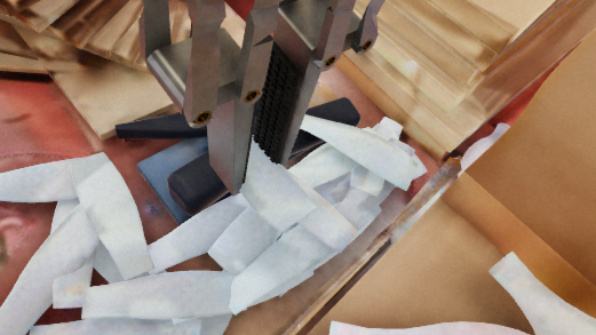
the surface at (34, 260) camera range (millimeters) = 256
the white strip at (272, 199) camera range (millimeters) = 229
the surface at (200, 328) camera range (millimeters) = 249
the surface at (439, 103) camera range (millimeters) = 339
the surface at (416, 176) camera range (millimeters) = 339
